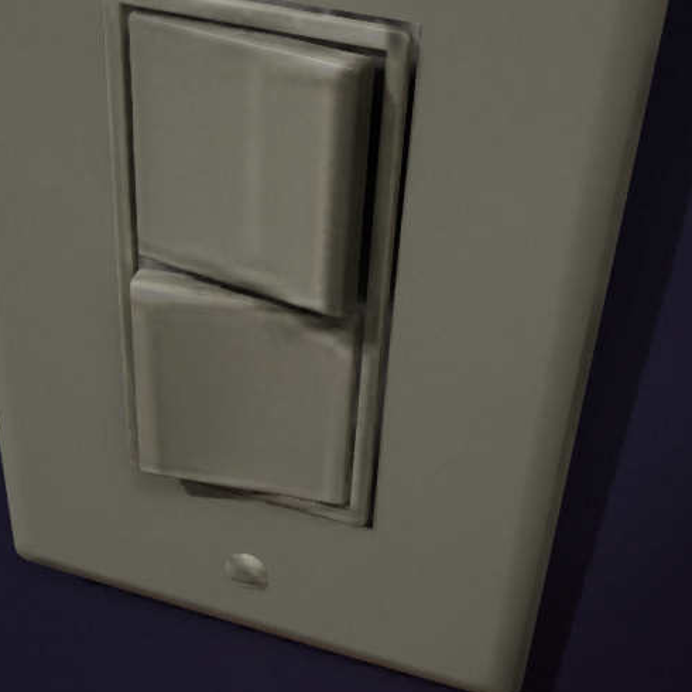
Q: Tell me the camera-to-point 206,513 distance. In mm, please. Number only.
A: 156
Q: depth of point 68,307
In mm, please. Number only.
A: 142
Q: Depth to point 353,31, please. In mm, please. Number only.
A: 109
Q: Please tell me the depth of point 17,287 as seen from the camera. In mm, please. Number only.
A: 143
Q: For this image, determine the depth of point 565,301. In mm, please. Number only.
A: 120
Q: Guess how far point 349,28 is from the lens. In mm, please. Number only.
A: 109
